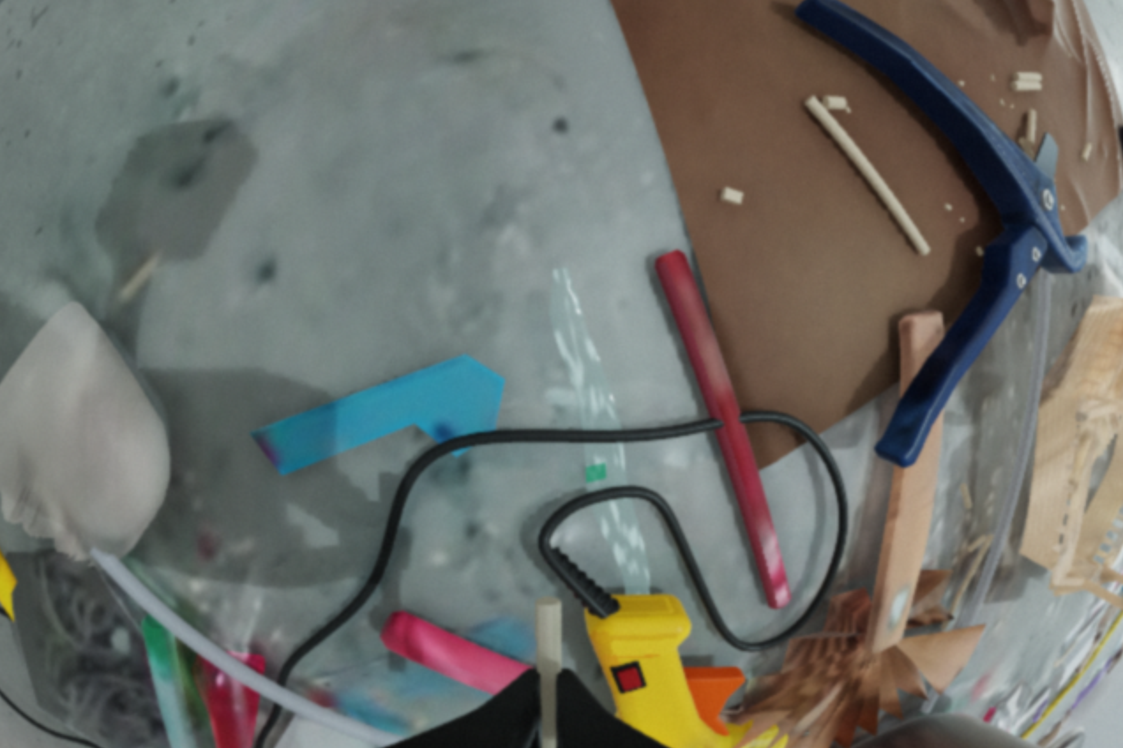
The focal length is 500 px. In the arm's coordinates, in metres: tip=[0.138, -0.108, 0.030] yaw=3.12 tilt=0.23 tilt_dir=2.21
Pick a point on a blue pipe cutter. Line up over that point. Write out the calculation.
Blue pipe cutter: at (1025, 194)
Going straight down, the gripper lands at: (529, 556)
Error right in the picture ≈ 0.197 m
Error up in the picture ≈ 0.128 m
Picture right, in the arm's axes = (cos(yaw), sin(yaw)) = (cos(3.12), sin(3.12)) = (-1.000, 0.022)
Picture up, in the arm's axes = (-sin(yaw), cos(yaw)) = (-0.022, -1.000)
Move = error right × picture right + error up × picture up = 0.197 × (-1.000, 0.022) + 0.128 × (-0.022, -1.000) = (-0.200, -0.124) m
Goal = tip + move = (0.138, -0.108) + (-0.200, -0.124) = (-0.062, -0.232) m
Length of the move = √((-0.200)² + (-0.124)²) = 0.235 m
Lined up before moving (within 0.02 m)? 0.235 ≥ 0.02, so no
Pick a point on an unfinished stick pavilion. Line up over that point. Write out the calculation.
Unfinished stick pavilion: at (1118, 366)
Going straight down, the gripper lands at: (529, 556)
Error right in the picture ≈ 0.291 m
Error up in the picture ≈ 0.055 m
Picture right, in the arm's axes = (cos(yaw), sin(yaw)) = (cos(3.12), sin(3.12)) = (-1.000, 0.022)
Picture up, in the arm's axes = (-sin(yaw), cos(yaw)) = (-0.022, -1.000)
Move = error right × picture right + error up × picture up = 0.291 × (-1.000, 0.022) + 0.055 × (-0.022, -1.000) = (-0.292, -0.049) m
Goal = tip + move = (0.138, -0.108) + (-0.292, -0.049) = (-0.154, -0.157) m
Length of the move = √((-0.292)² + (-0.049)²) = 0.296 m
Lined up before moving (within 0.02 m)? 0.296 ≥ 0.02, so no
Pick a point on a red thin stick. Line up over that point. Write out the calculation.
Red thin stick: at (694, 330)
Going straight down, the gripper lands at: (529, 556)
Error right in the picture ≈ 0.048 m
Error up in the picture ≈ 0.073 m
Picture right, in the arm's axes = (cos(yaw), sin(yaw)) = (cos(3.12), sin(3.12)) = (-1.000, 0.022)
Picture up, in the arm's axes = (-sin(yaw), cos(yaw)) = (-0.022, -1.000)
Move = error right × picture right + error up × picture up = 0.048 × (-1.000, 0.022) + 0.073 × (-0.022, -1.000) = (-0.050, -0.072) m
Goal = tip + move = (0.138, -0.108) + (-0.050, -0.072) = (0.088, -0.180) m
Length of the move = √((-0.050)² + (-0.072)²) = 0.088 m
Lined up before moving (within 0.02 m)? 0.088 ≥ 0.02, so no
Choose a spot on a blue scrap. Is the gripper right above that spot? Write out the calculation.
Blue scrap: at (417, 399)
Going straight down, the gripper lands at: (529, 556)
Error right in the picture ≈ -0.031 m
Error up in the picture ≈ 0.054 m
Picture right, in the arm's axes = (cos(yaw), sin(yaw)) = (cos(3.12), sin(3.12)) = (-1.000, 0.022)
Picture up, in the arm's axes = (-sin(yaw), cos(yaw)) = (-0.022, -1.000)
Move = error right × picture right + error up × picture up = -0.031 × (-1.000, 0.022) + 0.054 × (-0.022, -1.000) = (0.030, -0.055) m
Goal = tip + move = (0.138, -0.108) + (0.030, -0.055) = (0.168, -0.163) m
Length of the move = √(0.030² + (-0.055)²) = 0.063 m
Lined up (within 0.02 m)? 0.063 ≥ 0.02, so no
